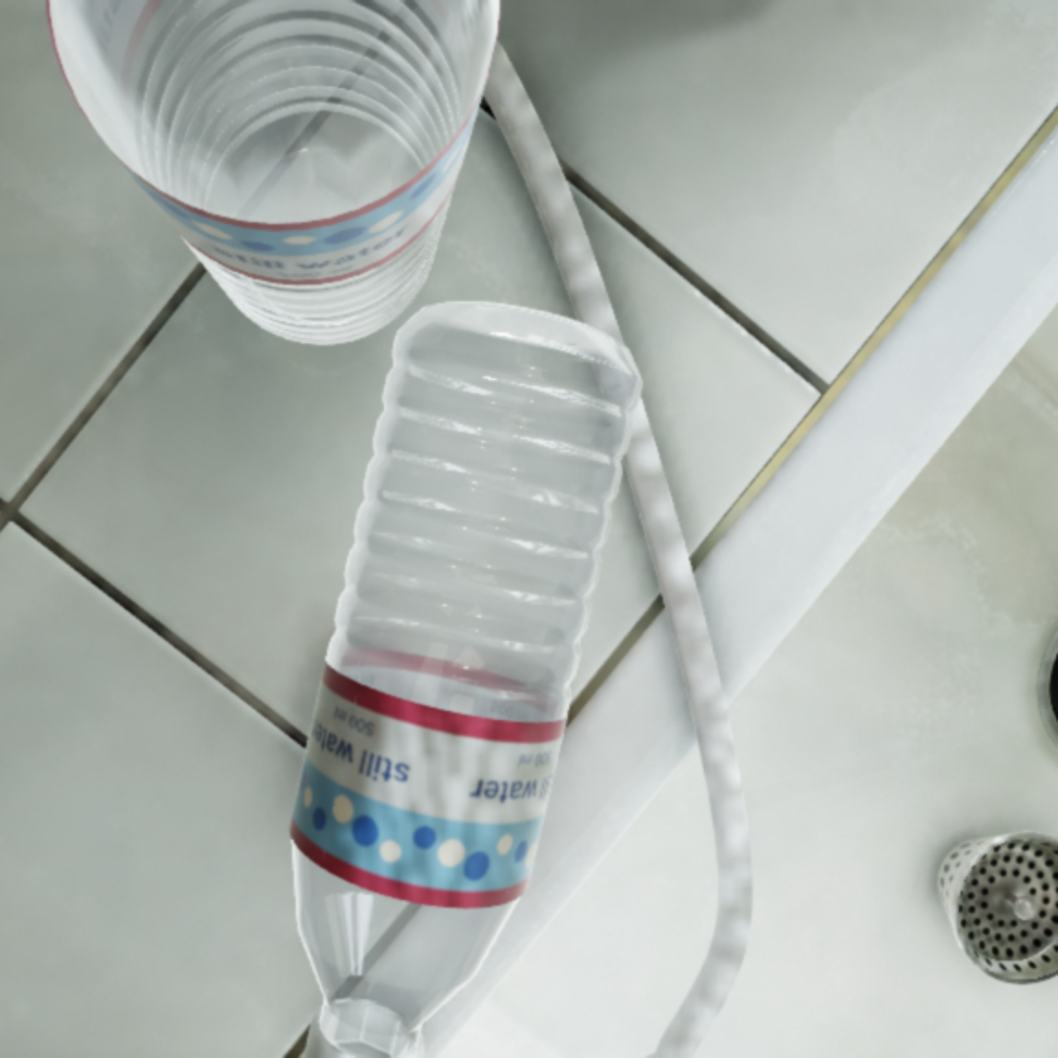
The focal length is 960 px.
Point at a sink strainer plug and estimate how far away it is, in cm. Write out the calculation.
Position in the image: (1033, 880)
Opposite edges: (999, 835), (1047, 978)
Apparent span = √((1047 − 999)² + (978 − 835)²) = 151 px
Actual span ≈ 8.2 cm
Depth = focal length × actual span ÷ apparent span = 960 × 8.2 ÷ 151 = 52.1 cm
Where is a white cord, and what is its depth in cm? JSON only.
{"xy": [700, 675], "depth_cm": 26.7}
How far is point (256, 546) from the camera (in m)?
0.272
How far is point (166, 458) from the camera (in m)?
0.270
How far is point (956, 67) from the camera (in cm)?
27.0
